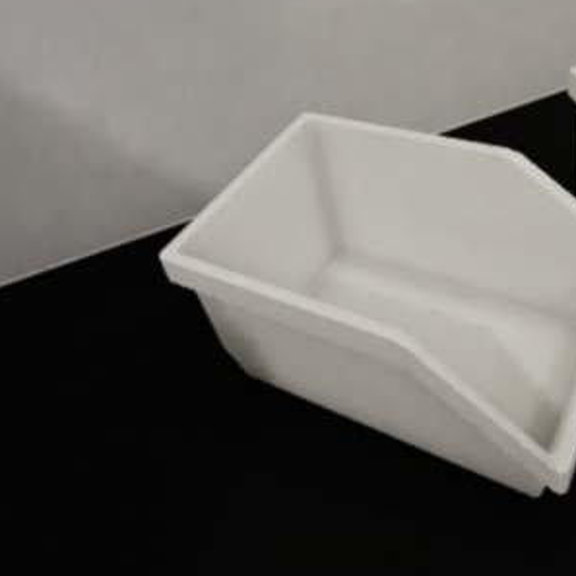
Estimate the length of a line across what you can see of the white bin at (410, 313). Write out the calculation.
Real span ≈ 17.3 cm
Opposite edges: (345, 414), (463, 139)
Span in pixels = sqrt((463 - 345)^2 + (414 - 139)^2) = 299 px
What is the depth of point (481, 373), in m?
0.404
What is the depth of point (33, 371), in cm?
46.7
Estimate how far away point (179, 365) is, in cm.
45.0
